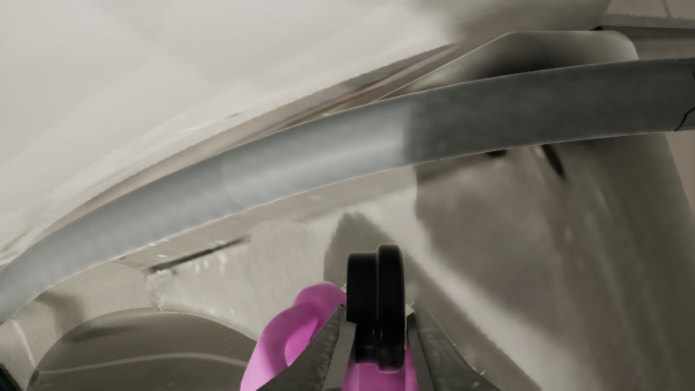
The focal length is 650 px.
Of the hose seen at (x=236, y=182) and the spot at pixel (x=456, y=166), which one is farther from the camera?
When the spot at pixel (x=456, y=166) and the hose seen at (x=236, y=182) are compared by camera distance, the farther is the spot at pixel (x=456, y=166).
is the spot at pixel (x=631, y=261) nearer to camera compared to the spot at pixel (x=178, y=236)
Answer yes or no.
yes
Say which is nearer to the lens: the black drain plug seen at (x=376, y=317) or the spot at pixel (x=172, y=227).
Of the black drain plug seen at (x=376, y=317) and the spot at pixel (x=172, y=227), the lower depth value goes to the black drain plug seen at (x=376, y=317).
